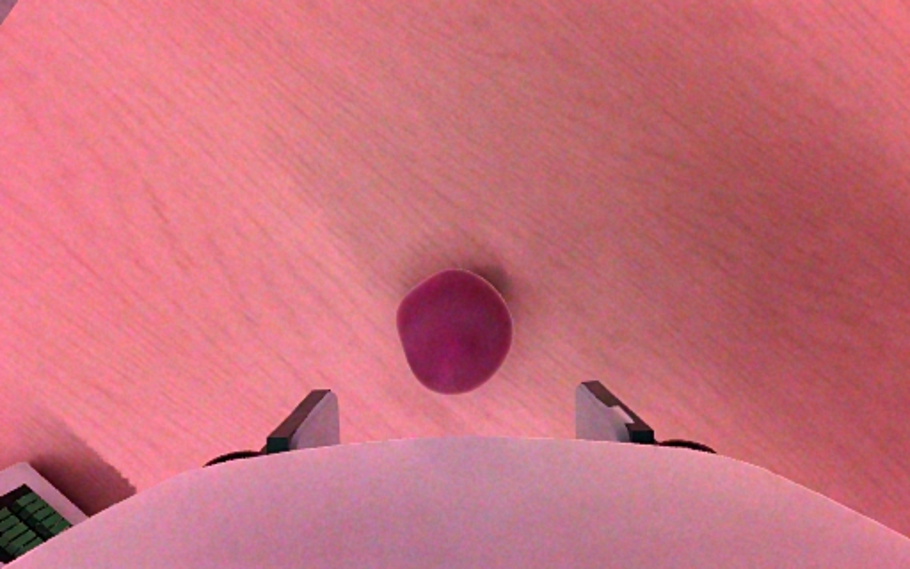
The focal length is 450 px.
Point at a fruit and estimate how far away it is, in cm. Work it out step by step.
Location: (468, 347)
Edge pixels: (428, 277), (482, 385)
Apparent span = sqrt((482 - 428)**2 + (385 - 277)**2) = 121 px
Physical span ~ 5.2 cm
Distance from the camera = focal length * physical span / apparent span = 450 * 5.2 / 121 = 19.3 cm
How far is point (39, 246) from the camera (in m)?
0.23
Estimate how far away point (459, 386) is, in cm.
18.6
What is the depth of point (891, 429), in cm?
23.4
